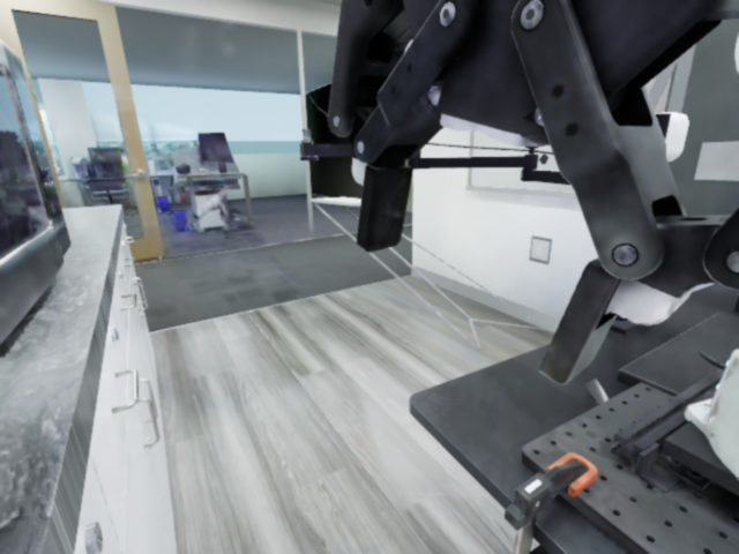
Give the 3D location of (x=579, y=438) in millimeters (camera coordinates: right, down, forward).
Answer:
(218, 167, 388)

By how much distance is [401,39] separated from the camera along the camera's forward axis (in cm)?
14.6

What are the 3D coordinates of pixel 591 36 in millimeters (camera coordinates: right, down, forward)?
(48, -52, 81)

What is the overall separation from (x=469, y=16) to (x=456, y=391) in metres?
0.457

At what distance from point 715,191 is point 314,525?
127.1cm

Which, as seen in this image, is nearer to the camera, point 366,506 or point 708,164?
point 708,164

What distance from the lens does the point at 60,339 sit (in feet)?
1.316

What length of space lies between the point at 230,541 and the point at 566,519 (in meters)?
1.095

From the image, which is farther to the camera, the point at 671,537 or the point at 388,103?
the point at 671,537

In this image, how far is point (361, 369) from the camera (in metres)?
1.917

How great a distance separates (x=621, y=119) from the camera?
0.327 feet

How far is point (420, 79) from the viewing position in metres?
0.113

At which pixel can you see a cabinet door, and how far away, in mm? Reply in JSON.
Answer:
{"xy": [140, 476], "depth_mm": 604}

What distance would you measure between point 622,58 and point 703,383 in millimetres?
514

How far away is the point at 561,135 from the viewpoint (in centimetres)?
8.4

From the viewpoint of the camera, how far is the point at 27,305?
41.1cm

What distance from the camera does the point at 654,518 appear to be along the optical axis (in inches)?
11.89

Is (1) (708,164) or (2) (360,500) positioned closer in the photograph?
(1) (708,164)
